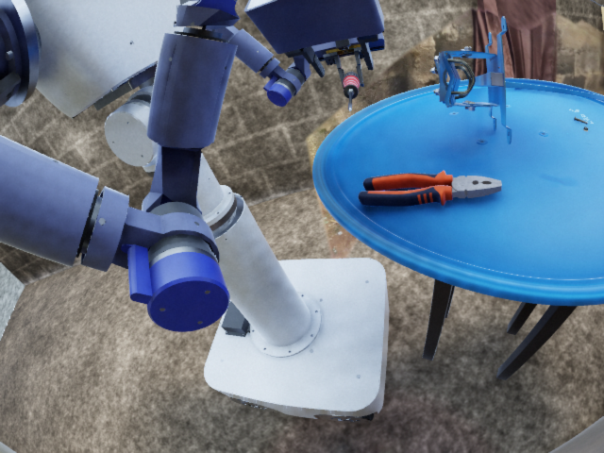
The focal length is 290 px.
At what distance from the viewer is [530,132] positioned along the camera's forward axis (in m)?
0.349

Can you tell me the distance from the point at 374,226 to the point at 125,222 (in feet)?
0.873

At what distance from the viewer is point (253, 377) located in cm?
82.6

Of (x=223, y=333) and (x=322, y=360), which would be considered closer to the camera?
(x=322, y=360)

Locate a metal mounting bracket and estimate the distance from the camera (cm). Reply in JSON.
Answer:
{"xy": [447, 92], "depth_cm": 33.2}

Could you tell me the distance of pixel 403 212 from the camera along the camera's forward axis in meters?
0.341

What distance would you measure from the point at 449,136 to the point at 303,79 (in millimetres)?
503

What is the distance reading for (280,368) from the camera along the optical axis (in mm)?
826

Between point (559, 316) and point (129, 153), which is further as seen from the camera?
point (559, 316)

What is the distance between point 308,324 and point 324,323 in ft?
0.176

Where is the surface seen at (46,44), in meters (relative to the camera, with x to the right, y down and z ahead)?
(-0.312, -0.222, 0.207)

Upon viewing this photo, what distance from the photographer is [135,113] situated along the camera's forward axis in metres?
0.367

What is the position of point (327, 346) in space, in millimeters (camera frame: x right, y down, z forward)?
(77, 368, 839)

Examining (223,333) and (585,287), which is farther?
(223,333)

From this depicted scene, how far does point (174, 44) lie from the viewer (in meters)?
0.175

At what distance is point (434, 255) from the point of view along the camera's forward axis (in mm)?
277

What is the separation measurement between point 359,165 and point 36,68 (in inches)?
18.89

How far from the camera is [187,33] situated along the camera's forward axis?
0.578 ft
